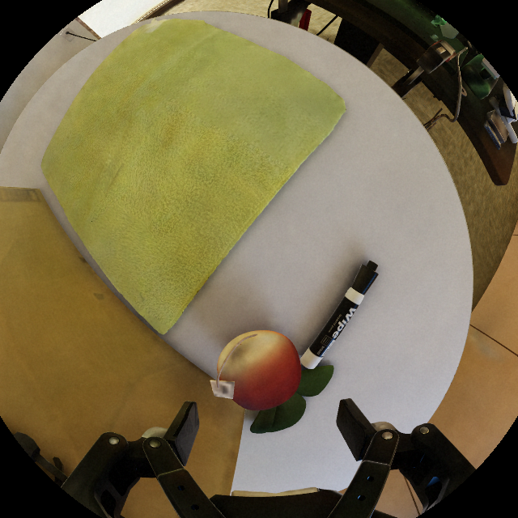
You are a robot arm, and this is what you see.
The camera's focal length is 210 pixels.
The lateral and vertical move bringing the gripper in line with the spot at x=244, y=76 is 0.8 inches left and 11.1 inches up.
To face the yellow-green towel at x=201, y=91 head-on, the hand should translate 2.6 inches left and 10.6 inches up.
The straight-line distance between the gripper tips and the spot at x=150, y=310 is 6.3 inches.
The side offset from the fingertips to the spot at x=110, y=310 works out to 6.7 inches left.
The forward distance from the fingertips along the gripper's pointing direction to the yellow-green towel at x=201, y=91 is 1.3 inches.
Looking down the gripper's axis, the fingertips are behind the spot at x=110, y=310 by 2.8 inches.
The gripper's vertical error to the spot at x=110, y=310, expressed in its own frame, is 1.6 inches up.
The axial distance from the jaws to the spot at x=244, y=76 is 1.0 inches.
